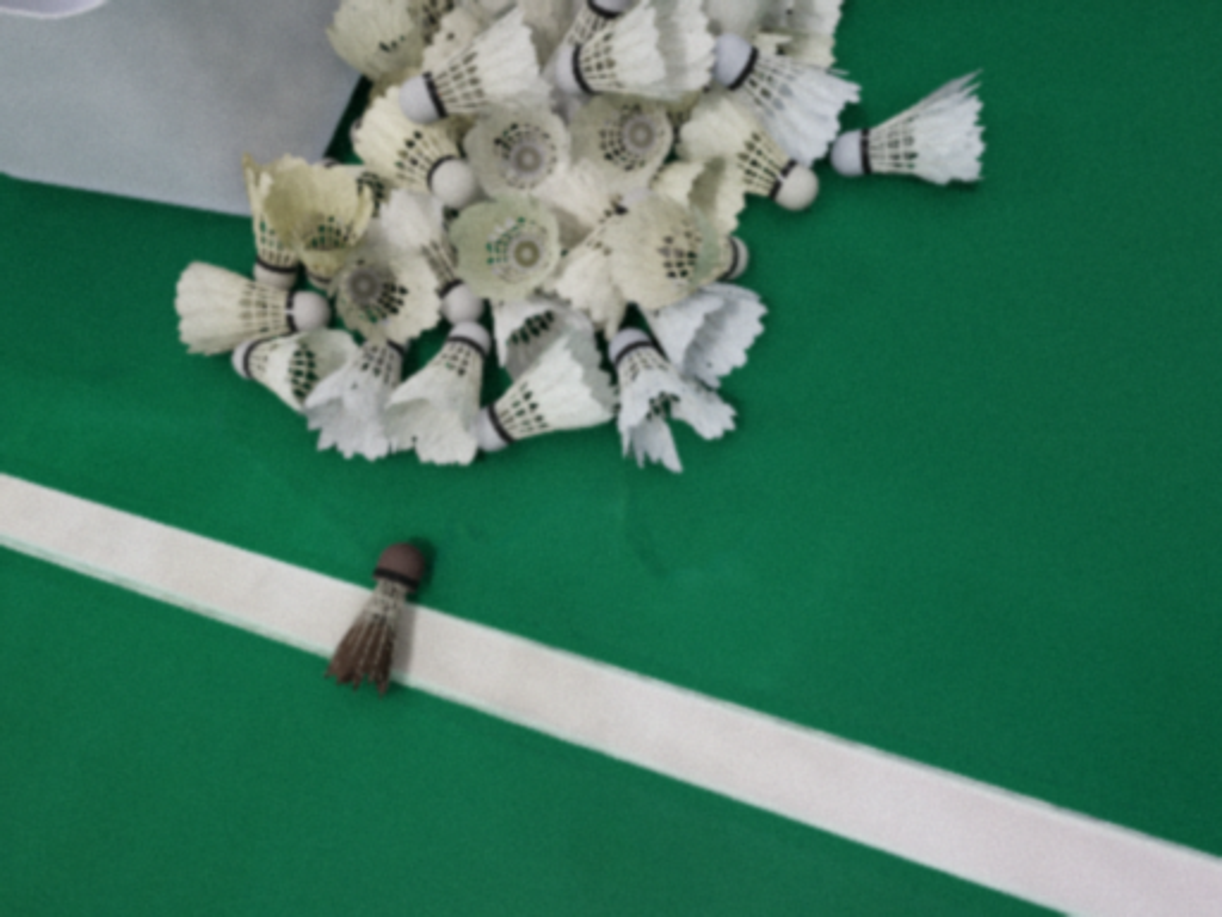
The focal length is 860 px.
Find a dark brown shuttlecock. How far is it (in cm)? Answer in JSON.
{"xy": [404, 579], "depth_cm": 47.5}
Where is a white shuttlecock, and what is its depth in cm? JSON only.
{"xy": [946, 144], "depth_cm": 47.4}
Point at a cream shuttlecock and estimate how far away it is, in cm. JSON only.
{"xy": [454, 182], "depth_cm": 48.7}
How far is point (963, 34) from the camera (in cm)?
54.9
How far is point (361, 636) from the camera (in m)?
0.46
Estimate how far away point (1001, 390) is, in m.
0.47
